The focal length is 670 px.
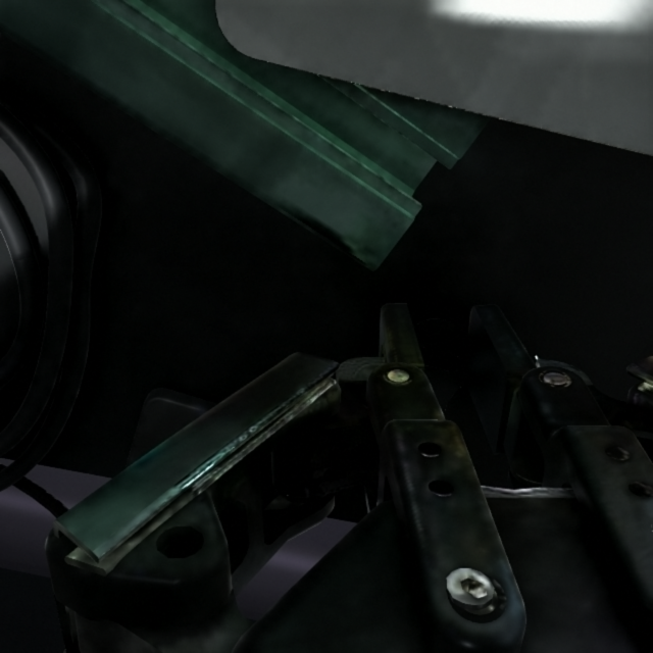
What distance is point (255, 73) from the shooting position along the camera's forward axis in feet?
0.390

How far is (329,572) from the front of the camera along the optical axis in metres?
0.086

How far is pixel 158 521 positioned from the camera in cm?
8.7

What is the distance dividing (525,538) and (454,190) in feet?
0.326

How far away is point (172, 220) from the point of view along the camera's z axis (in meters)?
0.173

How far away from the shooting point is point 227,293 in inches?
7.17

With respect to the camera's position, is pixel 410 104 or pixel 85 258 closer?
pixel 410 104

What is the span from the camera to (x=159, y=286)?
7.13 inches

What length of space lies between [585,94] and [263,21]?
1.98 inches

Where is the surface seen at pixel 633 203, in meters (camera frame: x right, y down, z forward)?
(0.079, -0.032, 0.171)

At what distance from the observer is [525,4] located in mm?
97

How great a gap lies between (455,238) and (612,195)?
0.041 m

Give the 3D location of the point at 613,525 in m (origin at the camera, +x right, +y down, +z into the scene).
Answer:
(0.038, 0.026, 0.087)

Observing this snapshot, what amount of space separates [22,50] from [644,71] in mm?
132

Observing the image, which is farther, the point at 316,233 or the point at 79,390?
the point at 79,390

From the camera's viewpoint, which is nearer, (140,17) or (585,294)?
(140,17)

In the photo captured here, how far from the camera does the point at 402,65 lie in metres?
0.100
